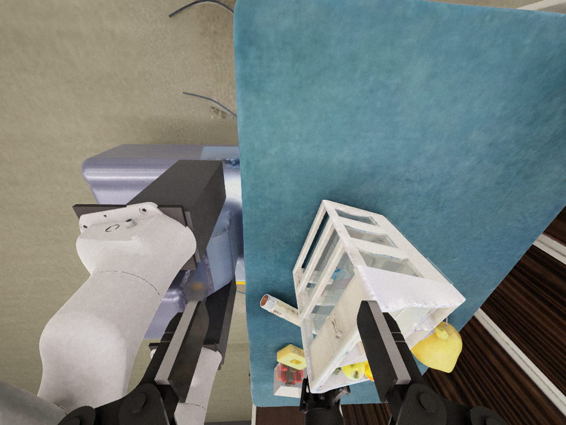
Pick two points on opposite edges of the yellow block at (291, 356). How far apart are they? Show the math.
True span ≈ 7.4 cm
Opposite edges: (288, 365), (296, 345)
Span in pixels = sqrt((296 - 288)^2 + (365 - 345)^2) = 22 px
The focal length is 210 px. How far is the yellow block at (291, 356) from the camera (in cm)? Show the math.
Depth = focal length * true span / span in pixels = 210 * 7.4 / 22 = 70.6 cm
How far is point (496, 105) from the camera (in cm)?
35.5
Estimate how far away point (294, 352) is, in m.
0.688
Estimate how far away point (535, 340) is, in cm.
78.7
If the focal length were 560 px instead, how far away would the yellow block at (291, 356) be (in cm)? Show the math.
Depth = focal length * true span / span in pixels = 560 * 7.4 / 22 = 188.4 cm
